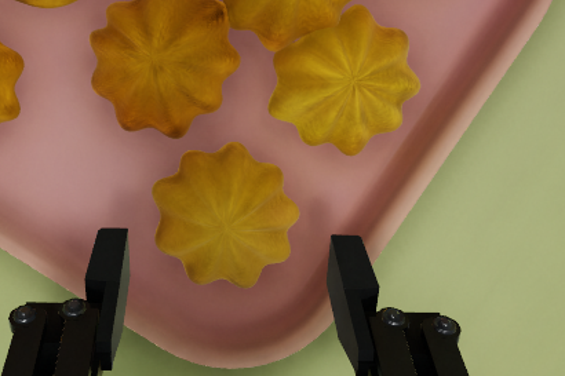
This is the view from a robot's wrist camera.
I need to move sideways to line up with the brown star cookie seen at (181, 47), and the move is 0.5 in to the left.
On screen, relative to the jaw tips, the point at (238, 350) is lower.
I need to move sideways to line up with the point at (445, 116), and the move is 2.5 in to the right.
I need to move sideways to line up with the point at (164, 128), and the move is 0.7 in to the left.
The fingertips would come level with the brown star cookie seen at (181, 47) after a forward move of 1.5 in.
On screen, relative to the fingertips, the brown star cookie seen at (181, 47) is higher.
